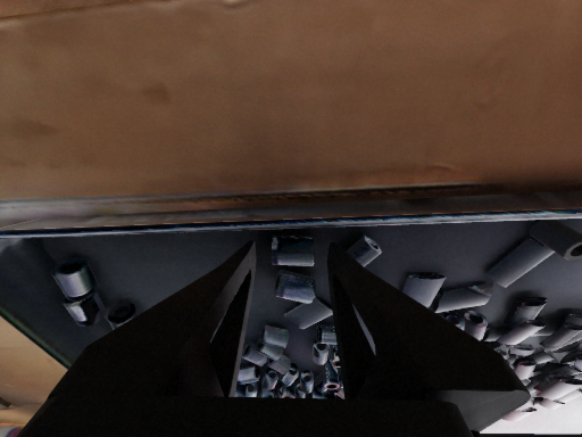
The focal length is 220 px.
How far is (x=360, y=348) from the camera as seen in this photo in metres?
0.09

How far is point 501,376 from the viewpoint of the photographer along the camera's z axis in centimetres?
3.9

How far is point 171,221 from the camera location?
10.3 centimetres

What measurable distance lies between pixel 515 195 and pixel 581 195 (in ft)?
0.09

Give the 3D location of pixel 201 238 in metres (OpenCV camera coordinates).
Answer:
(-0.051, 0.011, 0.126)

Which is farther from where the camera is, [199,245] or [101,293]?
[101,293]

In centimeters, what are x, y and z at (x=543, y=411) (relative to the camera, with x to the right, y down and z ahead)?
(29.9, 22.8, 25.8)

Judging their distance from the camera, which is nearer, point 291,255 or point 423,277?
point 291,255

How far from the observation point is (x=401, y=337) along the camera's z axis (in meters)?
0.05

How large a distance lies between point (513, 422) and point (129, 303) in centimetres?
46.6

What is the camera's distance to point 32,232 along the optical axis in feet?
0.30

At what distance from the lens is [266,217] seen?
10.1 cm

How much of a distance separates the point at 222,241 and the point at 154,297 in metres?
0.08

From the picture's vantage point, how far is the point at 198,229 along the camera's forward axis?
8.9 centimetres

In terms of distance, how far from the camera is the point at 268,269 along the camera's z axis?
5.44 inches

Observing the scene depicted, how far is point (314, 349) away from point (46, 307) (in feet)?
0.60

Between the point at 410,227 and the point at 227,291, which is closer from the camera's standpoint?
the point at 227,291
